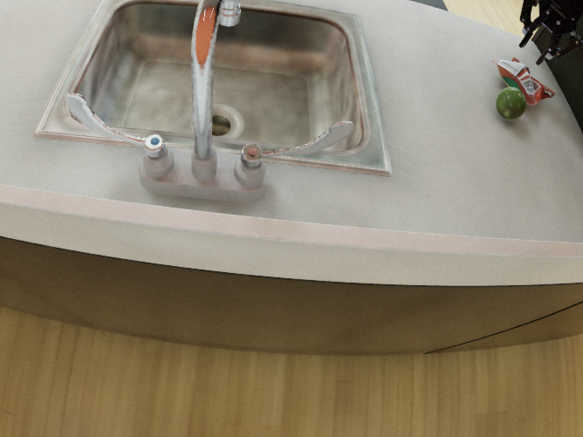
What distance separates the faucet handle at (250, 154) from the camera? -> about 0.384 m
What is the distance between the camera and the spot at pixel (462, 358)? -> about 1.297 m
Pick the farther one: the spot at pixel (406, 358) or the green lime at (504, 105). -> the spot at pixel (406, 358)
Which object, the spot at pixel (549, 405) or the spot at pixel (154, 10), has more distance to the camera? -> the spot at pixel (549, 405)
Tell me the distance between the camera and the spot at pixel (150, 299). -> about 0.548 m
